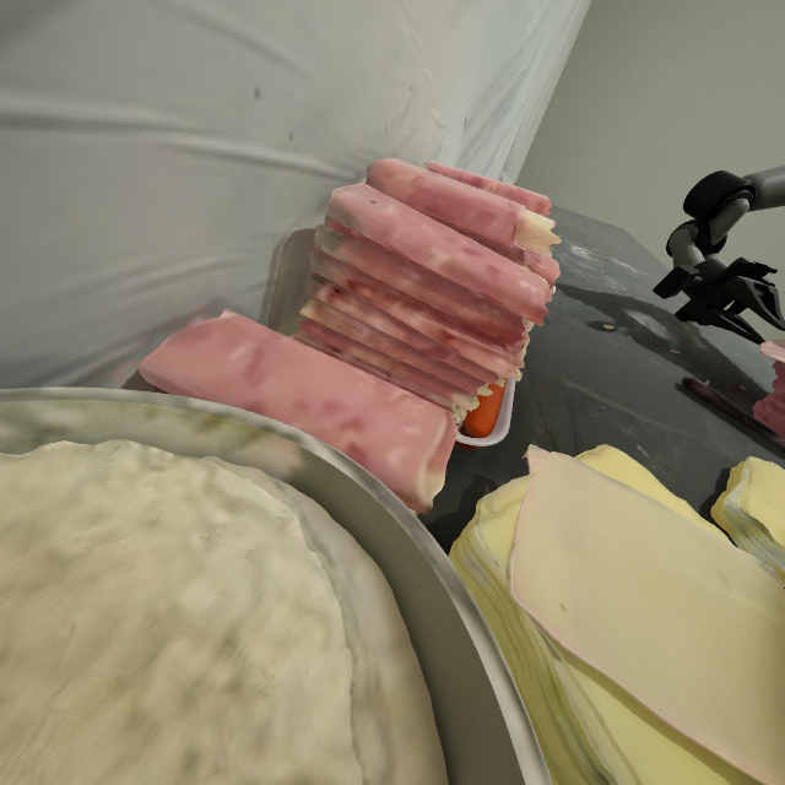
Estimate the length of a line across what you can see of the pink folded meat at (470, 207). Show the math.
Actual span ≈ 12.9 cm
Edges: (368, 166), (559, 243)
Apparent span = √((559 - 368)² + (243 - 166)²) = 206 px
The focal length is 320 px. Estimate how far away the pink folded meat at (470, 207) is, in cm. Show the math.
Depth = focal length · actual span / apparent span = 320 · 12.9 / 206 = 20.0 cm
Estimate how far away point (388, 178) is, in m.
0.203
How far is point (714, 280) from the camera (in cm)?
46.3
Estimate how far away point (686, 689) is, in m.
0.116
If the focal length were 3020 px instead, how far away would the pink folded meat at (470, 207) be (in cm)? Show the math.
Depth = focal length · actual span / apparent span = 3020 · 12.9 / 206 = 189.1 cm
